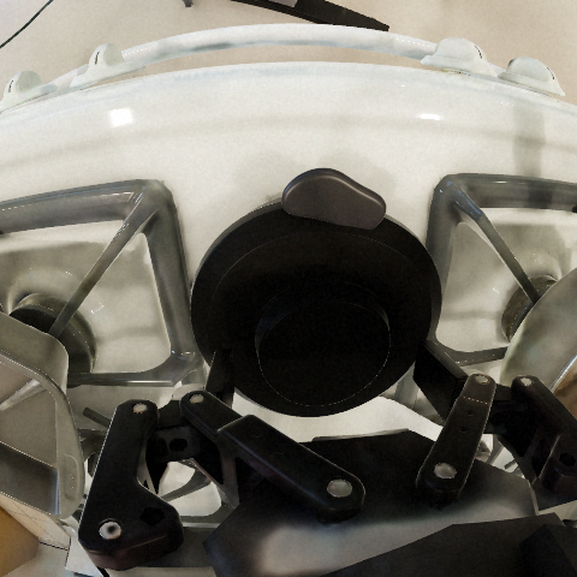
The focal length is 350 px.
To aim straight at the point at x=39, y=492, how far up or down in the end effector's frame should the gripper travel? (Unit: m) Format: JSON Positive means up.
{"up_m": -0.175}
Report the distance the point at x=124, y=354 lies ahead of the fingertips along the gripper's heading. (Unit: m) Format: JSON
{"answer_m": 0.092}
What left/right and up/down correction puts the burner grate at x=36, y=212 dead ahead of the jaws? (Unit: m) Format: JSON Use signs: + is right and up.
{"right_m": -0.161, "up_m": 0.071}
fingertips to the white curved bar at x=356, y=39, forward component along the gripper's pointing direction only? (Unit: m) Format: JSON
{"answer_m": 0.155}
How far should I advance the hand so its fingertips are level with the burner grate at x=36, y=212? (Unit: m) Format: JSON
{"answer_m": 0.026}
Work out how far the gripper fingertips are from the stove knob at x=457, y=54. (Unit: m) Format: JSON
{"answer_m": 0.226}
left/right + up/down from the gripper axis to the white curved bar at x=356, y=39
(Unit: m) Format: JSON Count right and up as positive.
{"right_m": 0.055, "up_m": 0.219}
